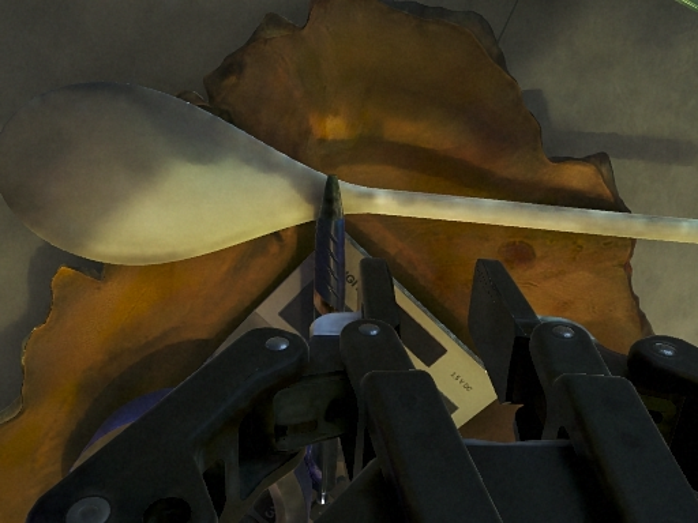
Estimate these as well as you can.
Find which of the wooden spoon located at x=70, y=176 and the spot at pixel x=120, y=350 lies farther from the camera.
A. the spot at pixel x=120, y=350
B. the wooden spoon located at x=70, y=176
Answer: A
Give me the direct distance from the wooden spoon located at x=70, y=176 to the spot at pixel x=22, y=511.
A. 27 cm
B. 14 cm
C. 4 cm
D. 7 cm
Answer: B
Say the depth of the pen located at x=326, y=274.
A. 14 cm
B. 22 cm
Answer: B
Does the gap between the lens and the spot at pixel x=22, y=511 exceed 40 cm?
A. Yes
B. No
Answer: B
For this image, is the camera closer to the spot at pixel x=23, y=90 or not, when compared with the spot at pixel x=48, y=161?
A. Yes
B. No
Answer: B
